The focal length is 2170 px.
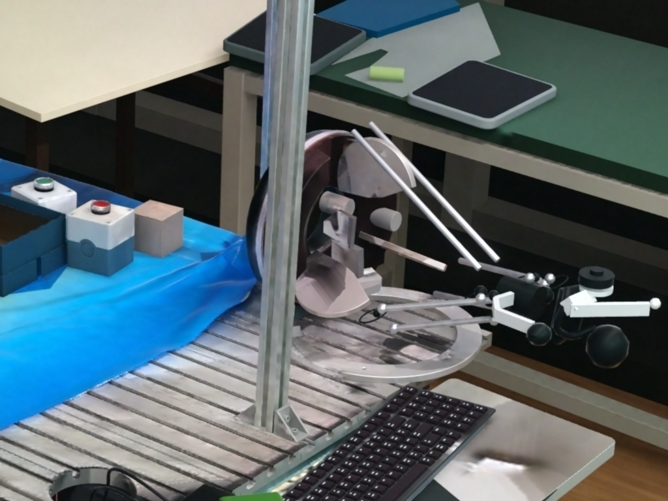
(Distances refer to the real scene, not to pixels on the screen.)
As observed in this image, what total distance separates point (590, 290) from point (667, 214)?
917 mm

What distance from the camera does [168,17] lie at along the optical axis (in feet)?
14.07

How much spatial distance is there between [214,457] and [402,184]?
0.45m

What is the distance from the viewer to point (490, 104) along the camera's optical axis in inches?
149.26

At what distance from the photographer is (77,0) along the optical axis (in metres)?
4.37

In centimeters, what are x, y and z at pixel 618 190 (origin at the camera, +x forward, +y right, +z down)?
(362.0, 47.6, -10.1)

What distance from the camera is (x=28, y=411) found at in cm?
270.4

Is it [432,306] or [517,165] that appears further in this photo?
[517,165]

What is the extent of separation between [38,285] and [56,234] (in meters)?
0.08

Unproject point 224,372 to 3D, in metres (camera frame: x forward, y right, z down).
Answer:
(2.841, -0.143, 0.160)

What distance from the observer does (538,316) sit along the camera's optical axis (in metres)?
2.80

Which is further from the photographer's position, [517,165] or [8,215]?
[517,165]

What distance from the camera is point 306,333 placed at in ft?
9.69

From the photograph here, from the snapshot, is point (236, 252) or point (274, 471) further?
point (236, 252)

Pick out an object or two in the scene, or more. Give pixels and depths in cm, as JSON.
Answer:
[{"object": "flat black slab", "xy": [452, 94], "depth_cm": 382.1}, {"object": "dark teal box", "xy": [28, 272], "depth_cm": 304.3}, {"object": "block", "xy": [167, 232], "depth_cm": 315.2}, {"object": "keyboard", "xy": [387, 471], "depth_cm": 260.3}]

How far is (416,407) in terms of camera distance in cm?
275.2

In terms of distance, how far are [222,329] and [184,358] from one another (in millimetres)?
90

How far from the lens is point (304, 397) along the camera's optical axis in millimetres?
2780
